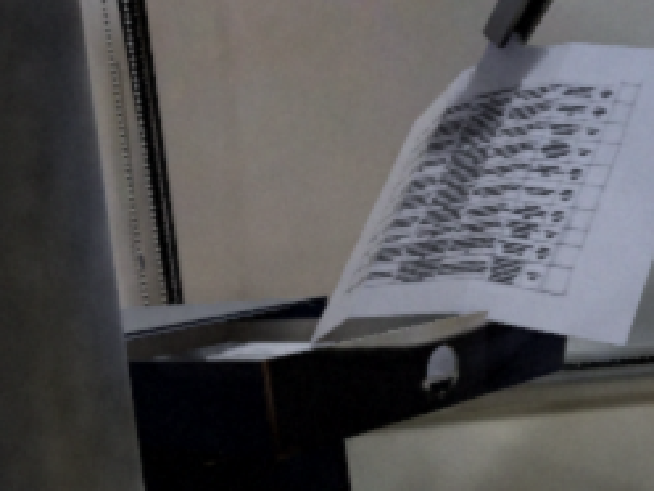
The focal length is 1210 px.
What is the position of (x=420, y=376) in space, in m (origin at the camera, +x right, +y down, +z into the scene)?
(0.056, 0.077, 0.714)

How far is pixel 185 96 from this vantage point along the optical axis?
3.990 feet

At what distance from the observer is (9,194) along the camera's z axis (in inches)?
15.90

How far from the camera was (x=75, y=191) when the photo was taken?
0.428 metres

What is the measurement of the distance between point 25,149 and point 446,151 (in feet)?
1.630

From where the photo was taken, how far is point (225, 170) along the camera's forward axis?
1209 millimetres

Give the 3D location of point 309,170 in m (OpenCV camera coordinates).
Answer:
(-0.016, -0.073, 1.183)

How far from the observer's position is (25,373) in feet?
1.325

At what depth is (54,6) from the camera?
428 mm

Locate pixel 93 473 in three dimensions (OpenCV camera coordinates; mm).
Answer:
(-79, 78, 422)

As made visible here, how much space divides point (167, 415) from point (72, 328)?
1.018 feet

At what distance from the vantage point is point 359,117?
1163 mm

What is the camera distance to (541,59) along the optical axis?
0.838 meters

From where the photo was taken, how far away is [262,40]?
118.8cm
